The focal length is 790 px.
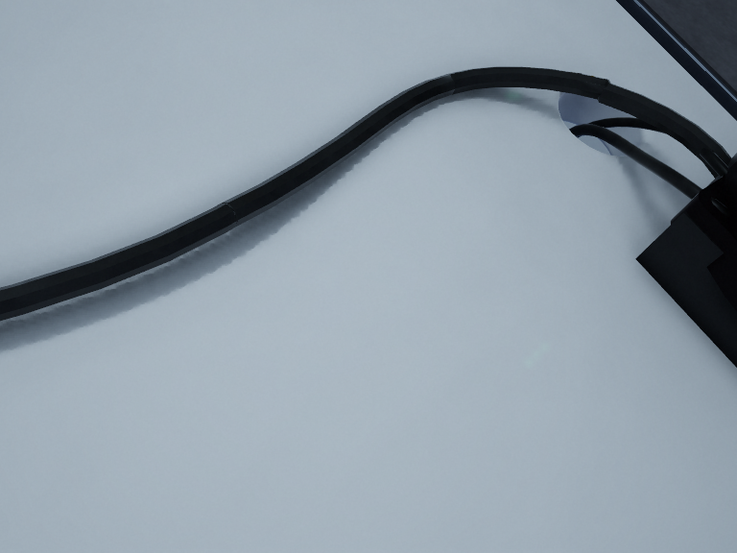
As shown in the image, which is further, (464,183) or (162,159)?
(464,183)

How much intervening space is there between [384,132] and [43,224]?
8.0cm

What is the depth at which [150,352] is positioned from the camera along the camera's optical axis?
14.1cm

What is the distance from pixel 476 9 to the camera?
225mm

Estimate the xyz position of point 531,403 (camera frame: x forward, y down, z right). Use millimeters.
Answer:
(160, 25, 32)

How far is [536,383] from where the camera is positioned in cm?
16.3

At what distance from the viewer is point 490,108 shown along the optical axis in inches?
8.04

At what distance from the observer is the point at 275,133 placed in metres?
0.178

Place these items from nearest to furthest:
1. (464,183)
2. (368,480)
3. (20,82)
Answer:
(368,480)
(20,82)
(464,183)

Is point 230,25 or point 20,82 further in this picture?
point 230,25

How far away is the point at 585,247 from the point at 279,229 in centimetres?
7.3

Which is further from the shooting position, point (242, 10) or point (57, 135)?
point (242, 10)

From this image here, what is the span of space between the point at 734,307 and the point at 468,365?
6.0 cm

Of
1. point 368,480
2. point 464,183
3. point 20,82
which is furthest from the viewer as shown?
point 464,183

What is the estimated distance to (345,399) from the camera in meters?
0.148

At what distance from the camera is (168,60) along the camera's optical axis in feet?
0.591

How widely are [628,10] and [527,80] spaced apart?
0.254 feet

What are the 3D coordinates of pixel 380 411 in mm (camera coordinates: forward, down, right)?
(149, 25, 2)

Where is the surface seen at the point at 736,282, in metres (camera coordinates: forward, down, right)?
(0.170, 0.001, 0.077)

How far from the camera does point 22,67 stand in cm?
16.6

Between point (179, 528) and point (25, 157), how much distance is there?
7.9cm

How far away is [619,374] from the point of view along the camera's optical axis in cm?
17.1

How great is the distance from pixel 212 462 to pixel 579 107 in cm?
15.2
